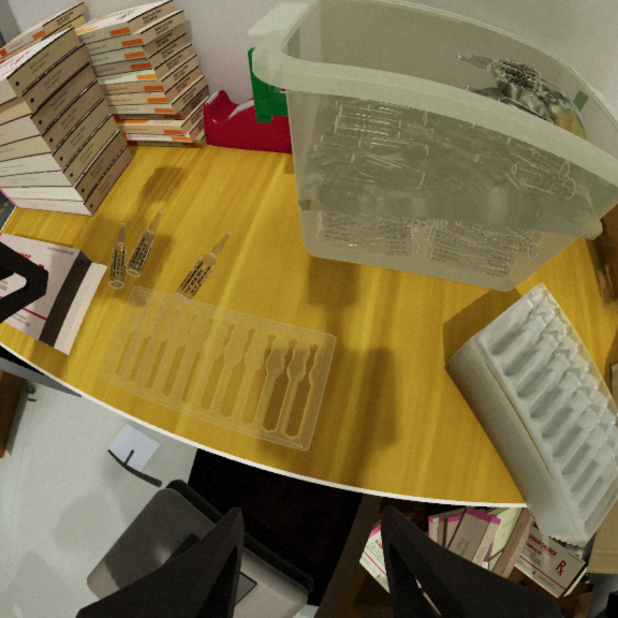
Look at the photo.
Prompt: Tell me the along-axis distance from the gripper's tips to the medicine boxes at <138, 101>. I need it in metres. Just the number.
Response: 0.251

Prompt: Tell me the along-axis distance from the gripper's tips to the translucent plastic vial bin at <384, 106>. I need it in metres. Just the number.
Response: 0.063

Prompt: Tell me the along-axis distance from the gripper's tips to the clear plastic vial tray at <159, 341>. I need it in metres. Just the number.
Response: 0.169

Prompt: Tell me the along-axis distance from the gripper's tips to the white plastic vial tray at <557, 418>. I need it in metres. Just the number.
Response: 0.086

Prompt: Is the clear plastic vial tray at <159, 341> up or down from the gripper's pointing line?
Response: up

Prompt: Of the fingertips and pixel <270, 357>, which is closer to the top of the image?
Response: pixel <270, 357>

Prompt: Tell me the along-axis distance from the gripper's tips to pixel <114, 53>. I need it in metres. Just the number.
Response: 0.185

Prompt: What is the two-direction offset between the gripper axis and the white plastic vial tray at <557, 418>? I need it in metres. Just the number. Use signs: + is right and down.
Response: 0.204, 0.026

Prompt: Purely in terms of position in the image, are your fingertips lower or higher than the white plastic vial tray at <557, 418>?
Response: lower

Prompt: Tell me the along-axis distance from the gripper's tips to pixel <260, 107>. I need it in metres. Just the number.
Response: 0.114

